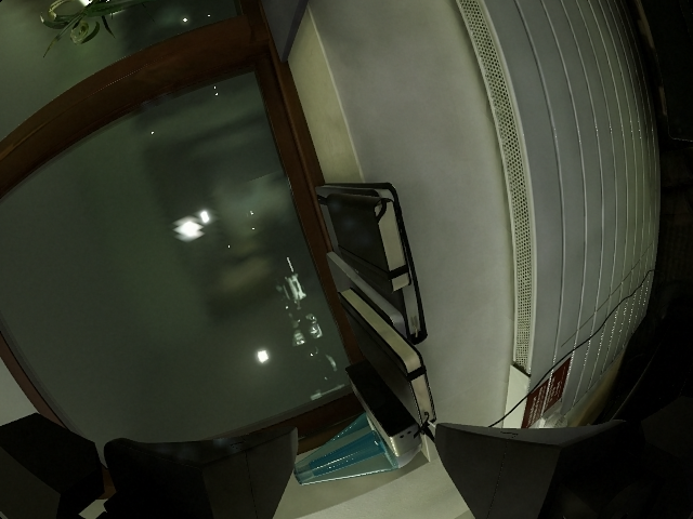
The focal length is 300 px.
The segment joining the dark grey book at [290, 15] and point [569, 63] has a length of 372 mm.
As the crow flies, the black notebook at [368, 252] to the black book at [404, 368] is 89 mm.
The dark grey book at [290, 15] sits 226 mm from the camera.
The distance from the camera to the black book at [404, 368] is 199 mm.
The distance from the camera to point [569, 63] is 269 mm.
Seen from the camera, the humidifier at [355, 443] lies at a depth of 415 mm.
